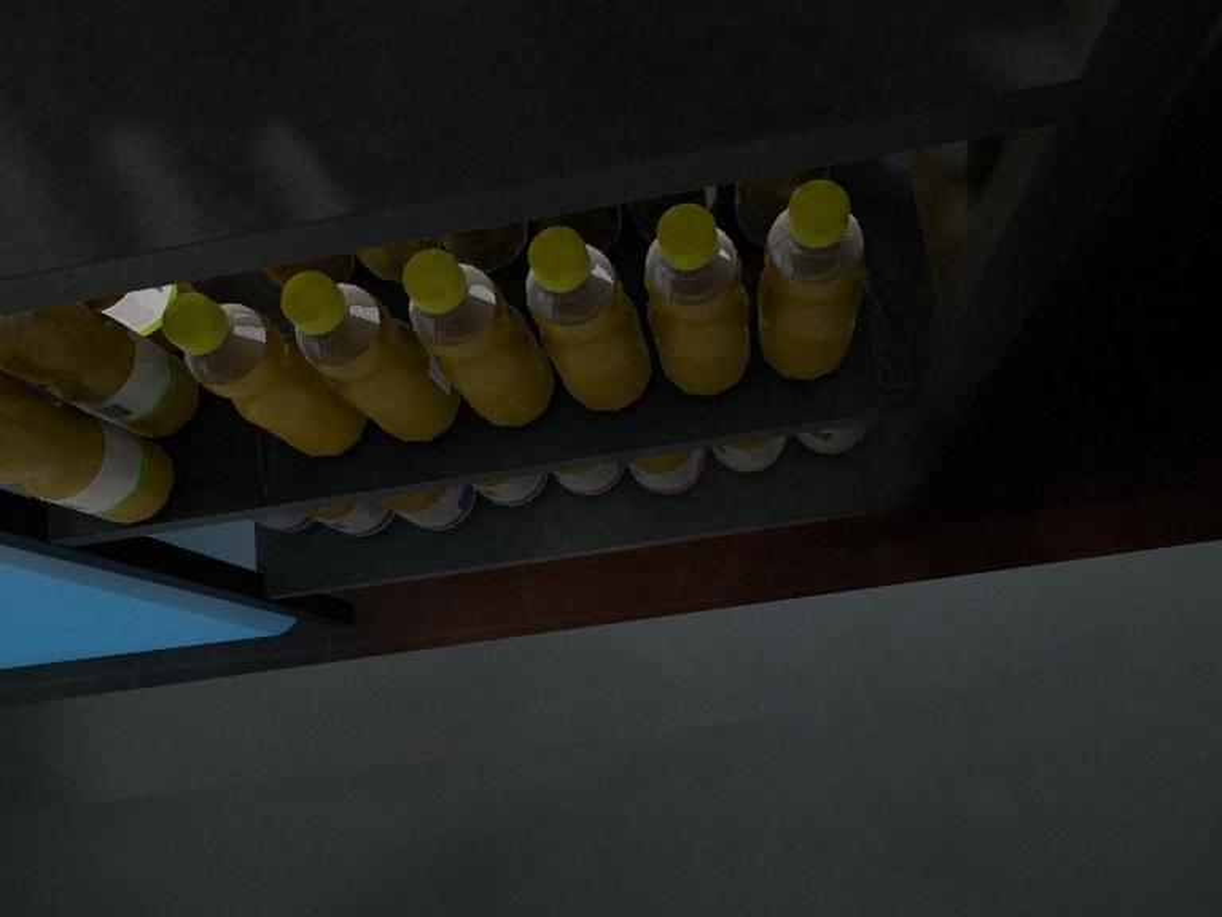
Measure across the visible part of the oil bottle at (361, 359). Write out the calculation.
True size: about 5.7 cm
Opposite edges: (335, 386), (400, 321)
Size in the image = sqrt((400 - 335)^2 + (386 - 321)^2) = 92 px
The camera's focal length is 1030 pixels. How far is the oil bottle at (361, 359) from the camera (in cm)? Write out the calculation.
Depth = focal length * true size / size in the image = 1030 * 5.7 / 92 = 63.8 cm
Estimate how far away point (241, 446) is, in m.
0.750
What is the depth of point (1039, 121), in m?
0.359
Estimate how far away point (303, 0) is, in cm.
39.0
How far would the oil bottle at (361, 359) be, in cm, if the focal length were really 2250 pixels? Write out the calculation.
Depth = focal length * true size / size in the image = 2250 * 5.7 / 92 = 139.4 cm
